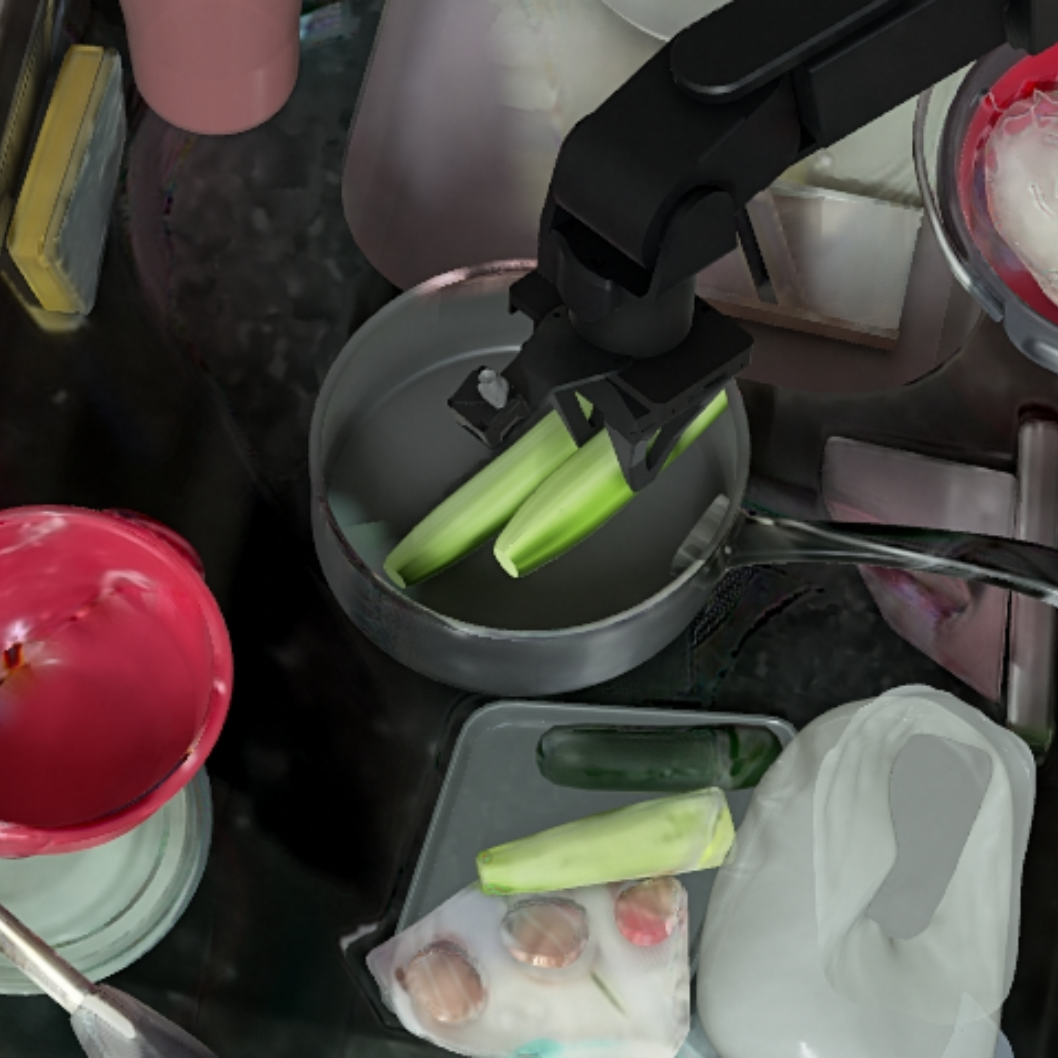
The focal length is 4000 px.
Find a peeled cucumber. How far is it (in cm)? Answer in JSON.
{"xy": [580, 847], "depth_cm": 196.0}
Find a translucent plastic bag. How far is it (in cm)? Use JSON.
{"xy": [838, 959], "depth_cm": 184.1}
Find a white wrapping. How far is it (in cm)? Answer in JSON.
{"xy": [613, 973], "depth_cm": 194.2}
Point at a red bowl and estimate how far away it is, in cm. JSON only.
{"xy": [31, 675], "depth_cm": 195.2}
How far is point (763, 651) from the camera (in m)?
2.034
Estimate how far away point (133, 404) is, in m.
2.082
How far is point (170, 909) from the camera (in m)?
1.907
